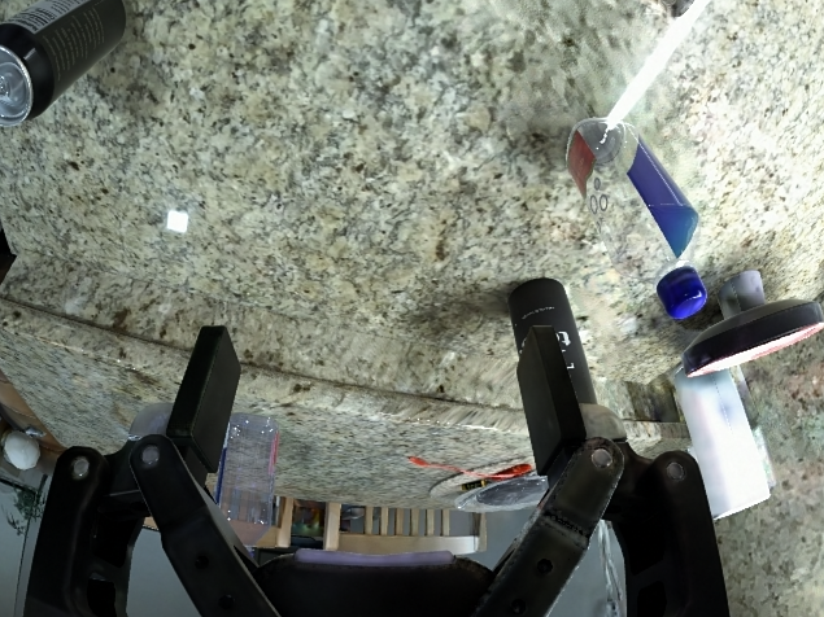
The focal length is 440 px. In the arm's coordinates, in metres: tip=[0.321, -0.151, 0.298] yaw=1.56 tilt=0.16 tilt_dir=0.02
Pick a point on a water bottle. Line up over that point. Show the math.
Water bottle: pixel (642, 204)
Spot straight below the gripper: (378, 47)
Offset right in the picture ≈ 0.170 m
Offset up in the picture ≈ -0.046 m
Picture right, in the arm's axes = (cos(yaw), sin(yaw)) = (cos(1.56), sin(1.56)) = (0.011, 1.000)
Picture up, in the arm's axes = (-sin(yaw), cos(yaw)) = (-1.000, 0.011)
Move = offset right × picture right + offset up × picture up = 0.170 × (0.011, 1.000) + (-0.046) × (-1.000, 0.011) = (0.048, 0.169) m
Target = tip + move = (0.321, -0.151) + (0.048, 0.169) = (0.369, 0.018) m
Distance to move = √(0.048² + 0.169²) = 0.176 m
Lined up before moving (within 0.02 m)? 0.176 ≥ 0.02, so no
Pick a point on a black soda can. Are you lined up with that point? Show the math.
Black soda can: pixel (31, 79)
Spot straight below the gripper: (378, 47)
Offset right in the picture ≈ -0.188 m
Offset up in the picture ≈ 0.052 m (as if seen from straight overhead; perspective puts the point's pixel below the landing spot)
Picture right, in the arm's axes = (cos(yaw), sin(yaw)) = (cos(1.56), sin(1.56)) = (0.011, 1.000)
Picture up, in the arm's axes = (-sin(yaw), cos(yaw)) = (-1.000, 0.011)
Move = offset right × picture right + offset up × picture up = -0.188 × (0.011, 1.000) + 0.052 × (-1.000, 0.011) = (-0.054, -0.187) m
Target = tip + move = (0.321, -0.151) + (-0.054, -0.187) = (0.267, -0.338) m
Distance to move = √((-0.054)² + (-0.187)²) = 0.195 m
Lined up (within 0.02 m)? 0.195 ≥ 0.02, so no
